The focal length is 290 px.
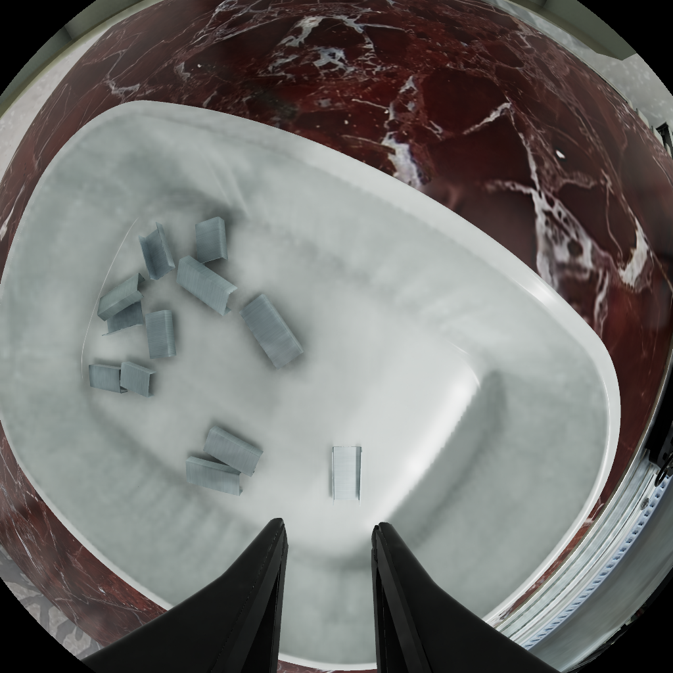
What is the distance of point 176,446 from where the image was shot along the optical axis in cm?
12.4

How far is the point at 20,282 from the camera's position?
6.9cm

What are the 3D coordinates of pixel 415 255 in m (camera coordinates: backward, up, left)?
(-0.079, 0.023, -0.023)

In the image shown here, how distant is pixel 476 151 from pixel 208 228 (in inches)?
5.58

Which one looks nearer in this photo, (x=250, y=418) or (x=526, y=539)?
(x=526, y=539)

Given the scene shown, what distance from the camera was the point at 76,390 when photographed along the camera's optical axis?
116mm

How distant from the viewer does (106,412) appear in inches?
4.90

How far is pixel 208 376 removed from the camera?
0.122 meters

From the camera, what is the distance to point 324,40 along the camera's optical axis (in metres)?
0.116

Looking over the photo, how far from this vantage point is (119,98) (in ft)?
0.396

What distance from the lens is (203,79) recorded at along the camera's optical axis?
11.9 centimetres

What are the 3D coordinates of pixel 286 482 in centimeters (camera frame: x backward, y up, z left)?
(-12.3, -7.0, 2.4)

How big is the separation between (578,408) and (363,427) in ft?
0.290

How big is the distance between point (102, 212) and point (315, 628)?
223 millimetres

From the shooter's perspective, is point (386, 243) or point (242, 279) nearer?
point (386, 243)

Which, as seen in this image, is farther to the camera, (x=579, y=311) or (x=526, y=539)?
(x=579, y=311)

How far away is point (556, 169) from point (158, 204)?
23.0 centimetres
